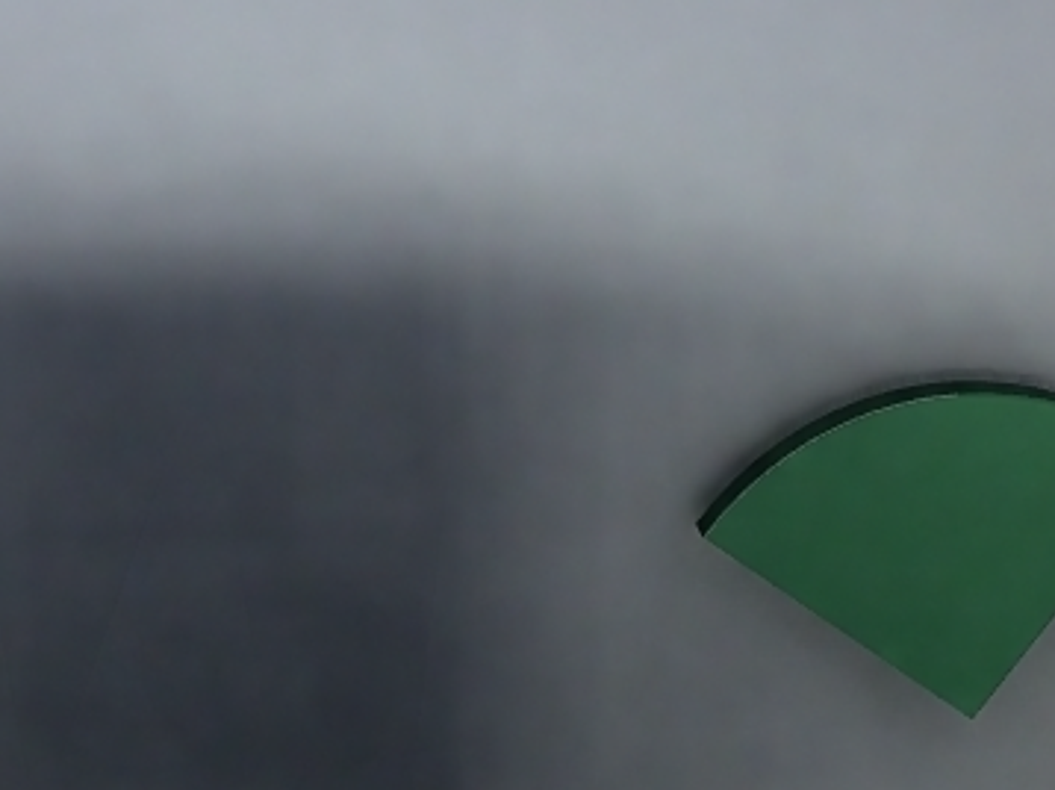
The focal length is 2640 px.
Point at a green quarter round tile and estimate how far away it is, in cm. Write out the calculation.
Position in the image: (859, 517)
Endpoints: (831, 624), (1020, 386)
Apparent size = sqrt((1020 - 831)^2 + (624 - 386)^2) = 304 px
Real size: about 2.3 cm
Distance = focal length * real size / apparent size = 2640 * 2.3 / 304 = 20.0 cm
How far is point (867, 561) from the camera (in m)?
0.197
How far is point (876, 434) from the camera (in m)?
0.195
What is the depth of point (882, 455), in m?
0.196
